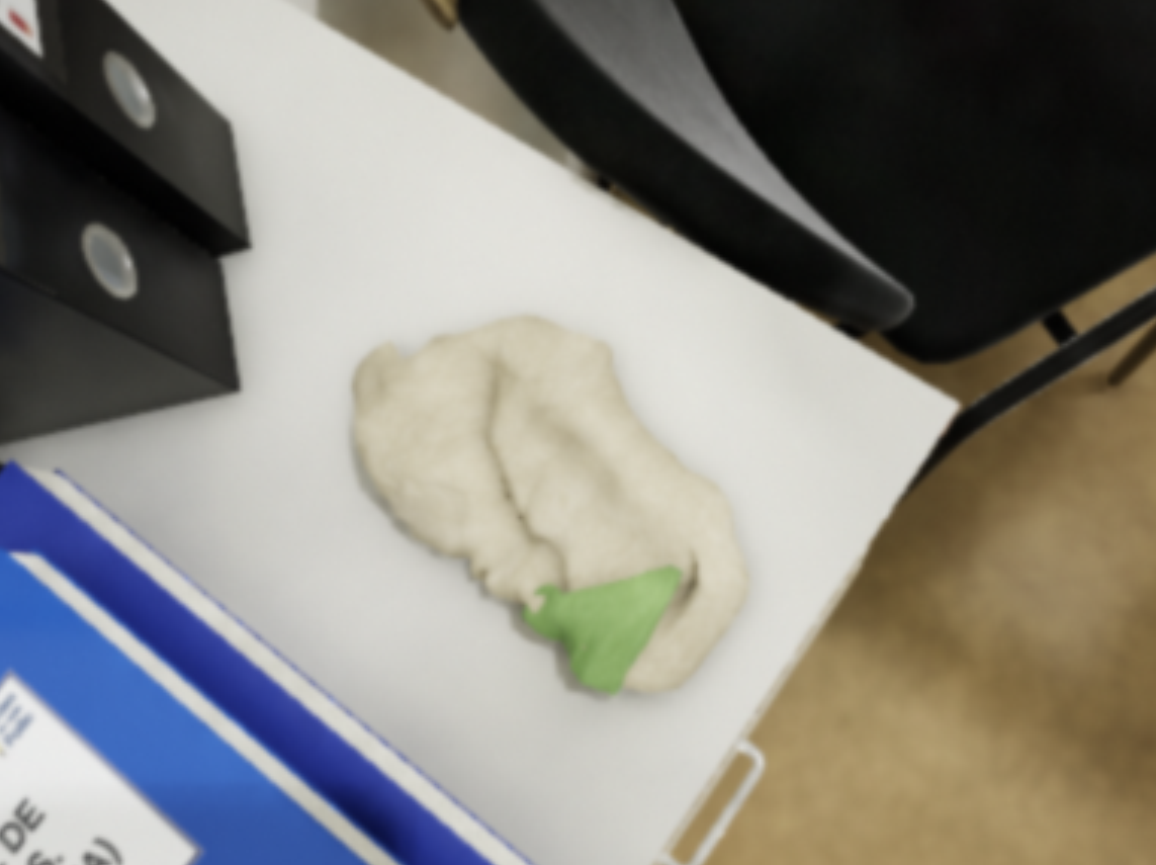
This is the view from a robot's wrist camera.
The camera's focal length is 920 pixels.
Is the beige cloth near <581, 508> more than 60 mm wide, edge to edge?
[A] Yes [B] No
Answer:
A
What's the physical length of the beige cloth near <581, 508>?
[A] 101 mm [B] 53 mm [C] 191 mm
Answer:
C
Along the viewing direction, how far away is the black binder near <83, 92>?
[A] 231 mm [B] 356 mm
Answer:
B
